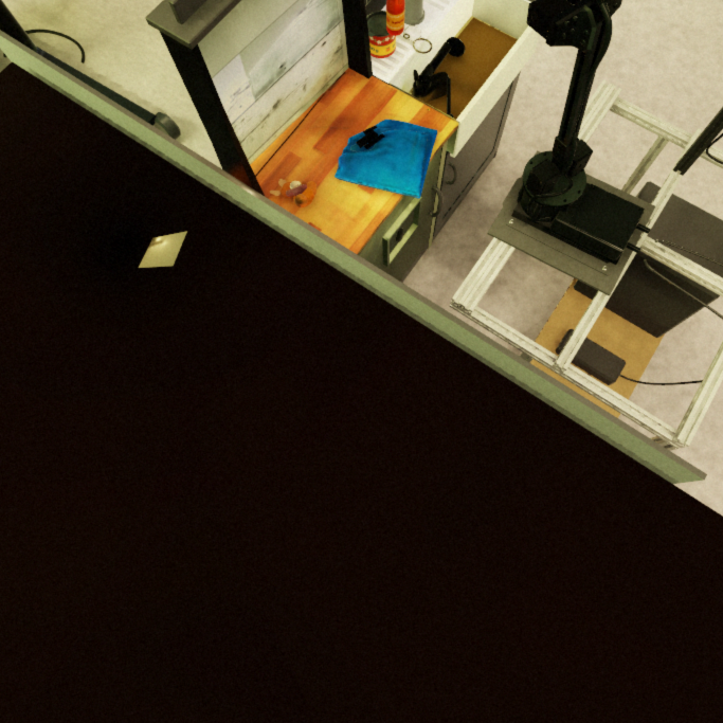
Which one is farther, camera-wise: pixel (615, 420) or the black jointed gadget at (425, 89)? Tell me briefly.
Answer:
The black jointed gadget at (425, 89), by depth.
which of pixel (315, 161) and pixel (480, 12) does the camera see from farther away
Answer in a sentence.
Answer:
I think pixel (480, 12).
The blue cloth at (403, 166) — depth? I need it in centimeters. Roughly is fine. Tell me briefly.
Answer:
102 cm or so.
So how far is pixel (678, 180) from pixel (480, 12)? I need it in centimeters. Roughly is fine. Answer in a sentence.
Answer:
It's about 58 cm.
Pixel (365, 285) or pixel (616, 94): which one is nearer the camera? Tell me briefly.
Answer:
Pixel (365, 285), I think.
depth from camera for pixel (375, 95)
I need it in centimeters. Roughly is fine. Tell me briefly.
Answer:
Depth: 107 cm.
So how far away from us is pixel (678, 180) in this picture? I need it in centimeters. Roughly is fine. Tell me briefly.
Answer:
Depth: 99 cm.
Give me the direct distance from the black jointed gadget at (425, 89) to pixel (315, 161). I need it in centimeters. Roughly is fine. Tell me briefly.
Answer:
Roughly 30 cm.
